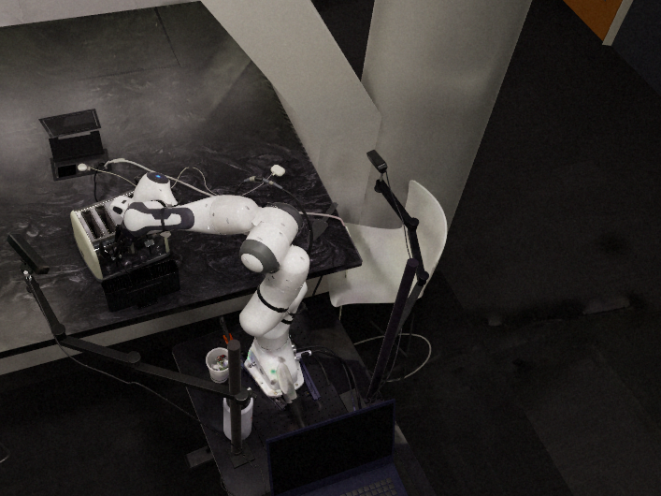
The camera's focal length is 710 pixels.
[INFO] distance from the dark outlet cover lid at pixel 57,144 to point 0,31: 0.9 m
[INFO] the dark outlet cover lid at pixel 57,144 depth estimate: 2.9 m
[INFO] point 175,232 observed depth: 2.7 m
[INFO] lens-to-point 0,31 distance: 3.3 m
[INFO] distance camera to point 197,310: 3.5 m
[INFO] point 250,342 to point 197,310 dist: 1.1 m
